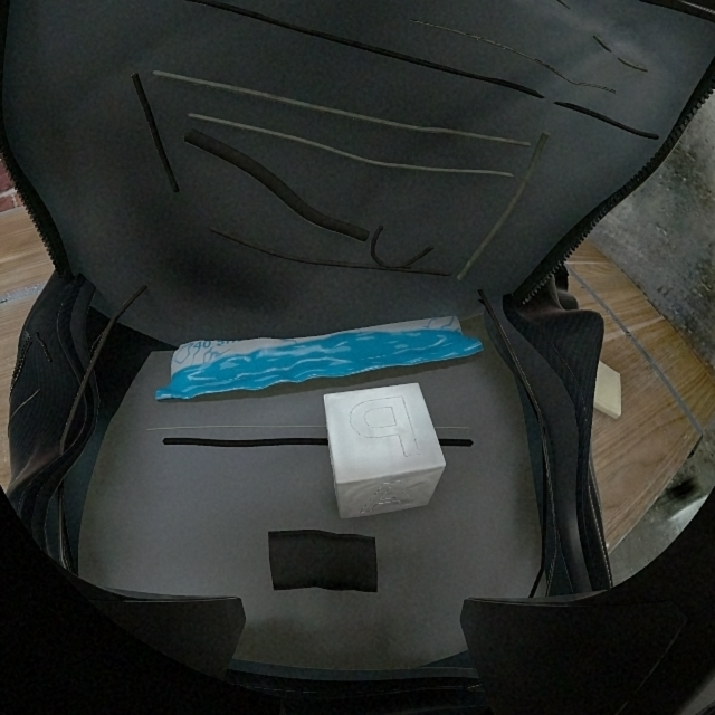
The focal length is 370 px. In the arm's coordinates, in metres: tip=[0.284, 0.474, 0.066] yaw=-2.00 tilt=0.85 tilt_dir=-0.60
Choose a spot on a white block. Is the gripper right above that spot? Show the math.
White block: at (407, 467)
Where the gripper would land: (324, 613)
Offset right in the picture ≈ 0.029 m
Offset up in the picture ≈ 0.066 m
Picture right, in the arm's axes = (cos(yaw), sin(yaw)) = (cos(-2.00), sin(-2.00)) = (-0.416, -0.909)
Picture up, in the arm's axes = (-sin(yaw), cos(yaw)) = (0.909, -0.416)
Move = offset right × picture right + offset up × picture up = 0.029 × (-0.416, -0.909) + 0.066 × (0.909, -0.416) = (0.048, -0.054) m
Target = tip + move = (0.284, 0.474) + (0.048, -0.054) = (0.332, 0.420) m
Length of the move = √(0.048² + (-0.054)²) = 0.072 m
Lined up (within 0.02 m)? 0.072 ≥ 0.02, so no
